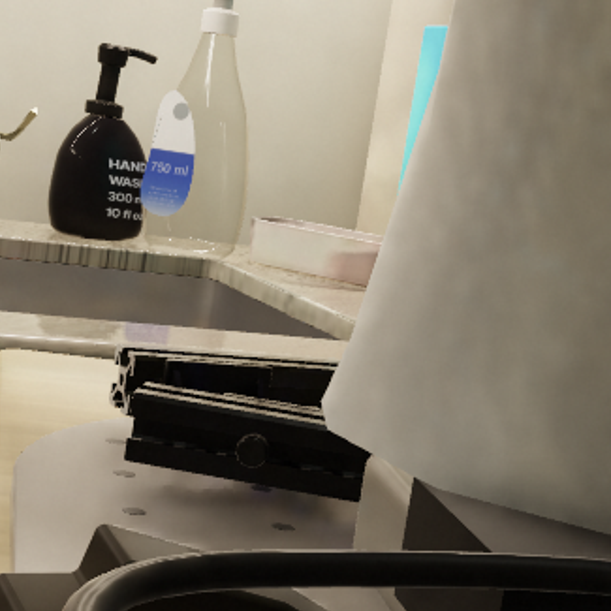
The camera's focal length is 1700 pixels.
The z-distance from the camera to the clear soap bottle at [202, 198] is 1.53 m.
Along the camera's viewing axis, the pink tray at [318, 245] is 1.52 m out.
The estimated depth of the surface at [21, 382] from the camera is 0.64 m.
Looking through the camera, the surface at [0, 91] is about 1.60 m away.
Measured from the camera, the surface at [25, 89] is 1.61 m away.
